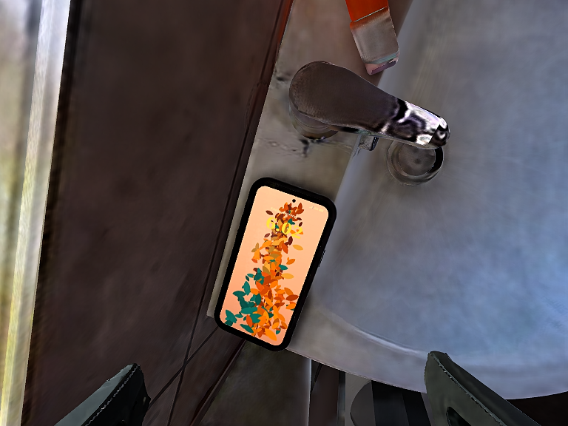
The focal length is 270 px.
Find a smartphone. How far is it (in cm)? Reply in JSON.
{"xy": [280, 288], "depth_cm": 26.5}
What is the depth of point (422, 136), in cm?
15.1
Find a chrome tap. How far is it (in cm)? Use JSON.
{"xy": [317, 90], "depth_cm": 16.3}
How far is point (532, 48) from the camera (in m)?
0.282
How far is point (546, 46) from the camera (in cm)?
27.5
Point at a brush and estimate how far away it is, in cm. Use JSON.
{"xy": [385, 52], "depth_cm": 19.5}
